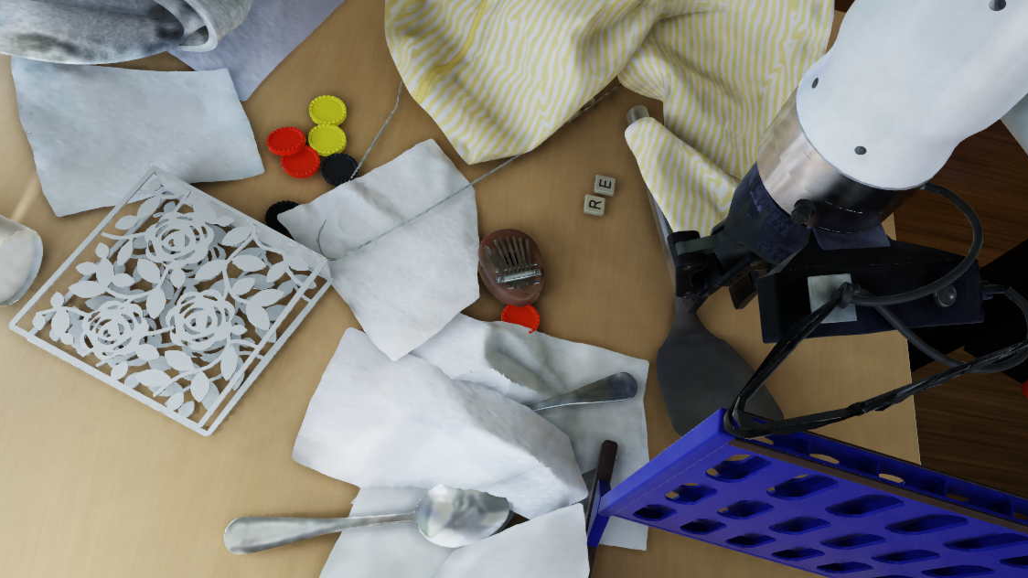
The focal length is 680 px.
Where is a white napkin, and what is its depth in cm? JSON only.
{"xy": [401, 282], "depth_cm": 56.1}
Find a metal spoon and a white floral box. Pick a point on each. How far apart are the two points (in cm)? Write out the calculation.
Metal spoon: pixel (444, 515), depth ≈ 49.8 cm
White floral box: pixel (117, 281), depth ≈ 49.1 cm
Difference across the image ≈ 29.3 cm
Depth difference = 49.8 − 49.1 = 0.7 cm
Total distance = √(difference across the image² + depth difference²) = √(29.3² + 0.7²) = 29.3 cm
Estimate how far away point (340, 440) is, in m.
0.495
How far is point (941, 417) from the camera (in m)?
1.487
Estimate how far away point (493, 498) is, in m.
0.497
